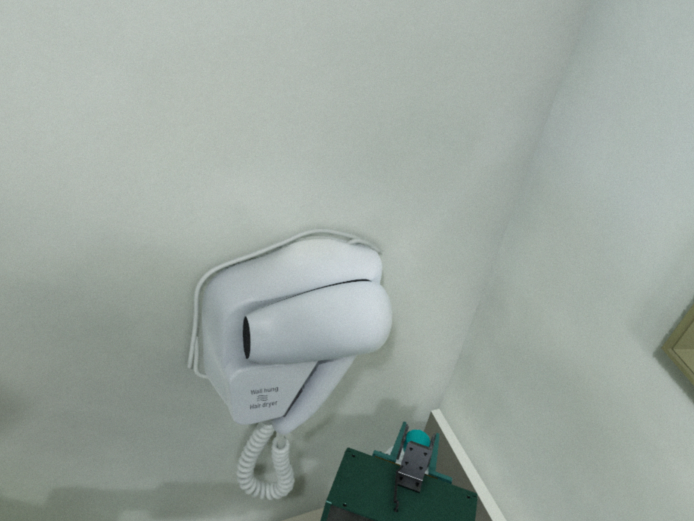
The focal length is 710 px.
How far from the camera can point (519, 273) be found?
0.788 metres

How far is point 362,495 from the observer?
2.372 feet

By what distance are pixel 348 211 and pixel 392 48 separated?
16.7 cm

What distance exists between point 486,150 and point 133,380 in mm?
425

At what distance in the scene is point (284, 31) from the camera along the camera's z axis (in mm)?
527

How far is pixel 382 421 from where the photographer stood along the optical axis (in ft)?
3.205

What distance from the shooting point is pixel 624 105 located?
0.610 meters

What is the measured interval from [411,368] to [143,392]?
34.5 centimetres

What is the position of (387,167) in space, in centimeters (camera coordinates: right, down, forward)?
(3.8, -8.7, 66.2)

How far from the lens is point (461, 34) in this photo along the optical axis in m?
0.594

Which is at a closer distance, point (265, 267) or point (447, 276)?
point (265, 267)

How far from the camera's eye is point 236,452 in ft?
2.895

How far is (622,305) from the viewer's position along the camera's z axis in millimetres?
652

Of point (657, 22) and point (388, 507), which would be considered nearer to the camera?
point (657, 22)

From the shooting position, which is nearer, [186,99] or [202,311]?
[186,99]

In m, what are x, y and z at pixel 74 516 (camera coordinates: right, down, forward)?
(-0.323, 0.302, 0.835)

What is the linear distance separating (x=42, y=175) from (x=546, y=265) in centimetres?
49.3
